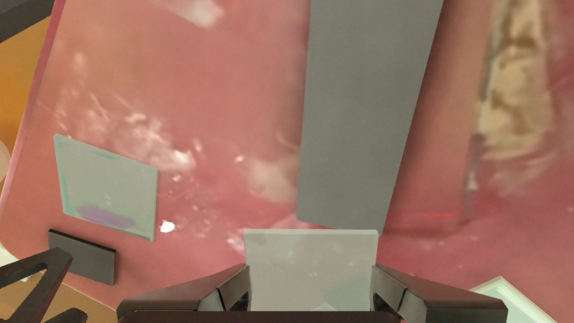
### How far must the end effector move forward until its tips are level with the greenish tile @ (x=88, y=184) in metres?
0.119

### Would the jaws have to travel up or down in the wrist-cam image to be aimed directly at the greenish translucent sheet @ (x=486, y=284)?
down

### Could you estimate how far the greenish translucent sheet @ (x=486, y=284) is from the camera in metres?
0.298

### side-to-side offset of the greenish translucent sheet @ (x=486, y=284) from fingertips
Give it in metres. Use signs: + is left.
-0.120

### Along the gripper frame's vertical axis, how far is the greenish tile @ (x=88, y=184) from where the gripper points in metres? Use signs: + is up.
+0.003

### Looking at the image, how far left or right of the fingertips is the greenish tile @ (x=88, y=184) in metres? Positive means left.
+0.151

